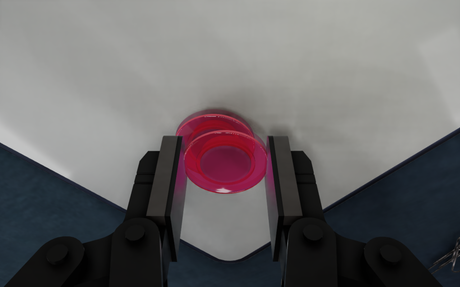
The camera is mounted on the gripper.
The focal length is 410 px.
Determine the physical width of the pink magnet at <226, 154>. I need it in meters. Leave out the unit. 0.029
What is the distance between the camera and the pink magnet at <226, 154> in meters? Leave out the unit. 0.138
